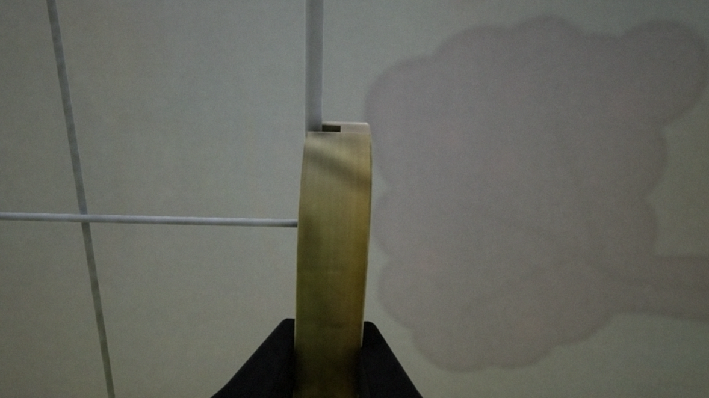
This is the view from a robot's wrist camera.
Give the lateral move that would center the gripper on the wire grid panel near (55, 217). (Unit: cm) Round it. Return JSON. Positive means right. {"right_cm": -6}
Operator here: in the gripper camera, should I jog up or down to aim at the wire grid panel near (55, 217)? Return JSON. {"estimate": "up"}
Give me the depth of the wire grid panel near (55, 217). (Unit: cm) Round it. Return JSON. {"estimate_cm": 11}
